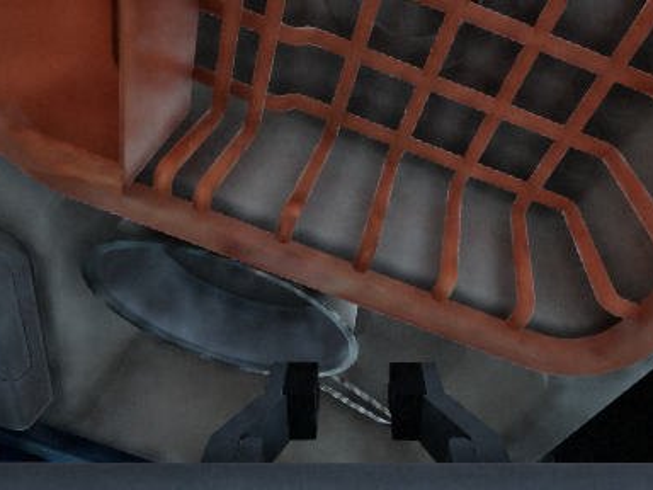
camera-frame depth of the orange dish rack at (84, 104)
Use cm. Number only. 12
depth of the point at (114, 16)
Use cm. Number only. 12
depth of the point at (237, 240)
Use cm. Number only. 11
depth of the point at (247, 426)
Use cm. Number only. 12
